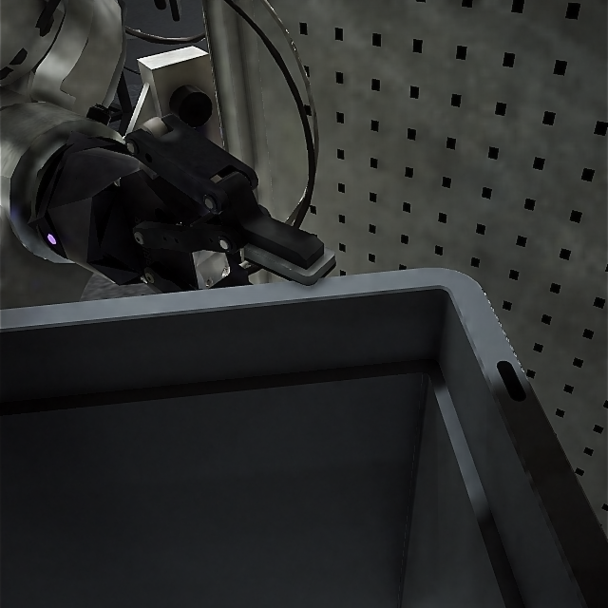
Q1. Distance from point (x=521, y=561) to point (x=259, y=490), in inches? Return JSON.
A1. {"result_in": 6.4}

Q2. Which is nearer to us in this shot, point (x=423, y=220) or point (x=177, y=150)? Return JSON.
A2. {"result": "point (x=177, y=150)"}

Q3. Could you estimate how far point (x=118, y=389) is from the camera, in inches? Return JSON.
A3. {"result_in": 10.3}

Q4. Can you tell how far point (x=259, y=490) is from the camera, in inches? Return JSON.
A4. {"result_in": 12.4}

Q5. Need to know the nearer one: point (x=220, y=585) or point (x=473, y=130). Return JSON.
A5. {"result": "point (x=220, y=585)"}

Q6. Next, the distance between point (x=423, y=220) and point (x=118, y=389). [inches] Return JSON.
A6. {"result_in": 15.4}

